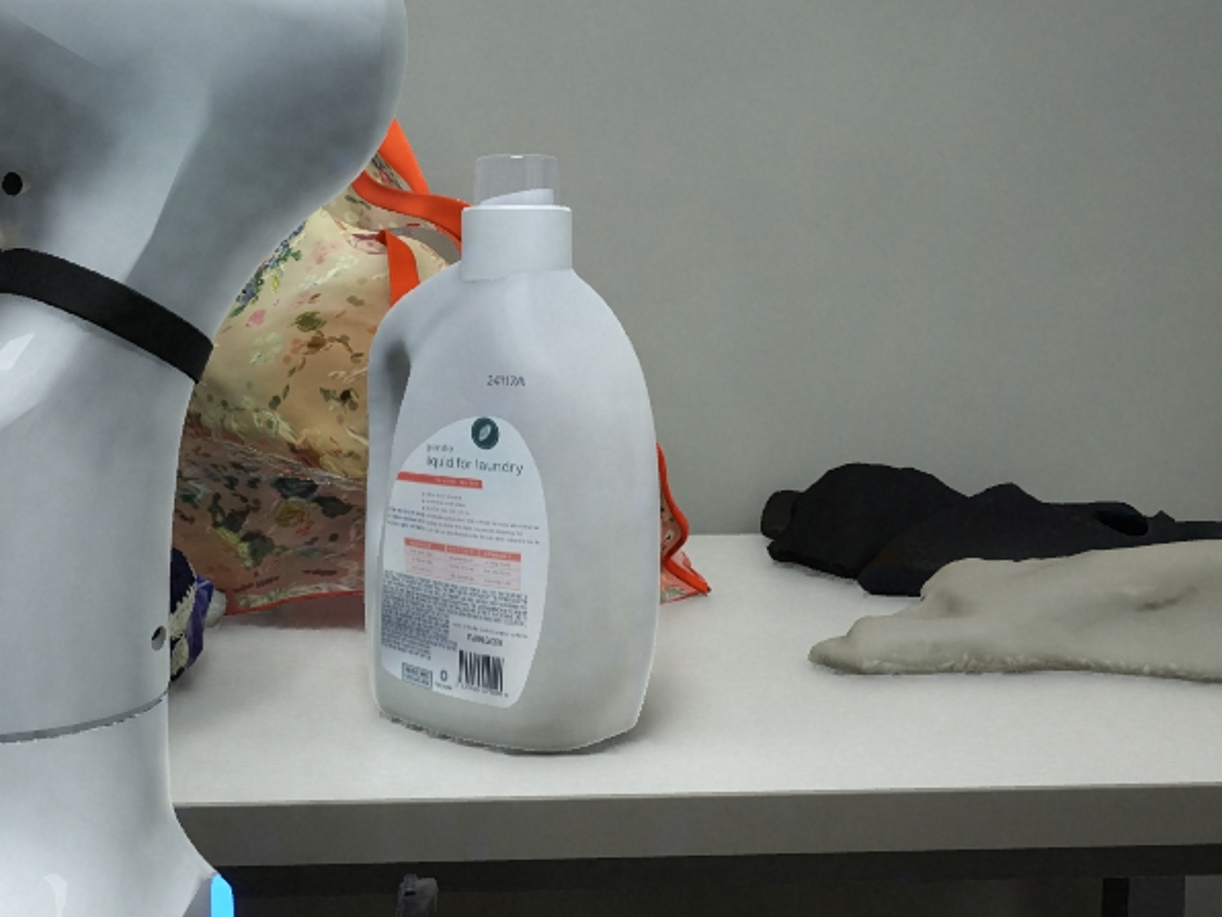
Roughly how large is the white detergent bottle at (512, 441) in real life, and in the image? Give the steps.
Actual size: about 27.4 cm
Edge pixels: (512, 205), (512, 748)
Size in the image = 748 - 205 = 543 px
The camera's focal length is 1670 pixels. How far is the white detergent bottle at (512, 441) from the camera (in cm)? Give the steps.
Distance from the camera = focal length * actual size / size in the image = 1670 * 27.4 / 543 = 84.3 cm
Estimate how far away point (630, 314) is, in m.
1.526
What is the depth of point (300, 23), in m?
0.456
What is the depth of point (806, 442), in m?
1.547
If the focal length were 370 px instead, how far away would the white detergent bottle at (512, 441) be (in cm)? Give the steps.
Distance from the camera = focal length * actual size / size in the image = 370 * 27.4 / 543 = 18.7 cm
